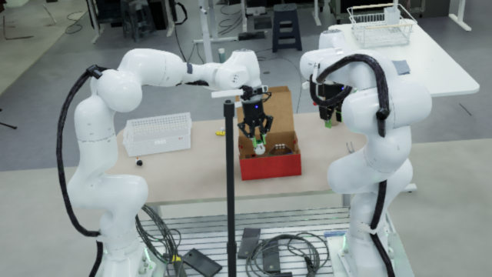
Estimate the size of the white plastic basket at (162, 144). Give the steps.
Real size ≈ 31.0 cm
Edge pixels: (123, 139), (190, 130)
Apparent size = √((190 - 123)² + (139 - 130)²) = 68 px
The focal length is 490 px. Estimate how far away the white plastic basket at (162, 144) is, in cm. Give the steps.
Distance = focal length × real size / apparent size = 490 × 31.0 / 68 = 223.4 cm
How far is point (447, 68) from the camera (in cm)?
259.6
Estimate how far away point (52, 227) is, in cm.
319.7
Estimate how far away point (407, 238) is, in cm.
282.3
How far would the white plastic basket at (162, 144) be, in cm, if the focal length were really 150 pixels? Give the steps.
Distance = focal length × real size / apparent size = 150 × 31.0 / 68 = 68.4 cm
